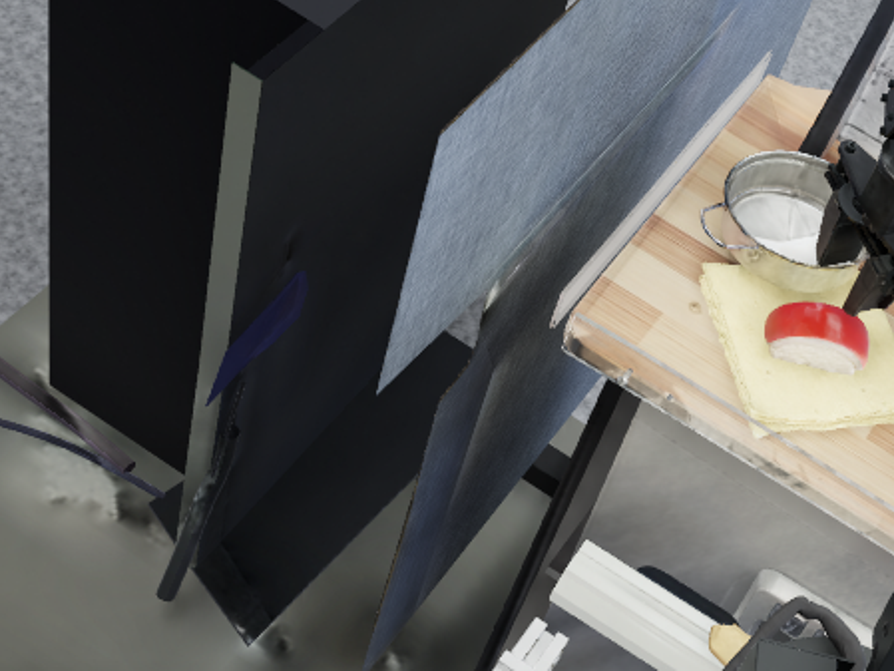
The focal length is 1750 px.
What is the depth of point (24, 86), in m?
1.735
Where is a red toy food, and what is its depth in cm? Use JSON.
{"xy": [785, 325], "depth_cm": 96.6}
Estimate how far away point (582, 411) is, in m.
1.672
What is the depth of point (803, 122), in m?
1.122
